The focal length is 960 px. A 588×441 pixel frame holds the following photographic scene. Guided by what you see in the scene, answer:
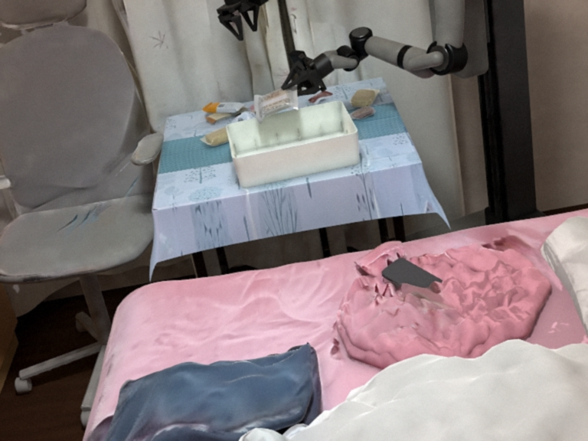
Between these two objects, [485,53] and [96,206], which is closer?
[485,53]

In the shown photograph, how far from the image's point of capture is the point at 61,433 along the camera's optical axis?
2814 millimetres

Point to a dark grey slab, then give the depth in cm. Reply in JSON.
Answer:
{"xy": [400, 268], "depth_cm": 214.1}

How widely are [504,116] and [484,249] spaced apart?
28.48 inches

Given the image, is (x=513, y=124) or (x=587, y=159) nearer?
(x=513, y=124)

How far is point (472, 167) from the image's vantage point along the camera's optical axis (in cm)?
340.5

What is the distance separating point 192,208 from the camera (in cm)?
240.8

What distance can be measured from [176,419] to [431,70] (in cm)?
115.7

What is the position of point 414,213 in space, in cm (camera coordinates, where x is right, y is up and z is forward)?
(30.5, 1.8, 242.9)

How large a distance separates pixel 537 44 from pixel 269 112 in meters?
1.160

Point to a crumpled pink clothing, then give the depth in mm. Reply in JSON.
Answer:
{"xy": [453, 312], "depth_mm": 1957}

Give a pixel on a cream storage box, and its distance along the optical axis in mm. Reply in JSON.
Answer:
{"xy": [305, 129], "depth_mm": 2630}

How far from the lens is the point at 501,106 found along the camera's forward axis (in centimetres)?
272.7

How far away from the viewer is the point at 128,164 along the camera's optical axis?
298.7 centimetres

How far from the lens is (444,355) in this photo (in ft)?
6.019

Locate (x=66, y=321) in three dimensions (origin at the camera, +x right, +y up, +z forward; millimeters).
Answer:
(-805, -356, 3387)

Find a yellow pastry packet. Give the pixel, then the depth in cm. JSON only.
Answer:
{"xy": [219, 137], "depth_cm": 270.1}

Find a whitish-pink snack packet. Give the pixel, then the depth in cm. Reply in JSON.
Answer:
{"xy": [266, 108], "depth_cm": 253.1}

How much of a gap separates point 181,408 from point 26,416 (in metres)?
1.346

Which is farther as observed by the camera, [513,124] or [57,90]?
[57,90]

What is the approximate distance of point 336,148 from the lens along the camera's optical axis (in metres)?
2.403

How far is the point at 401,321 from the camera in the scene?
6.358 feet
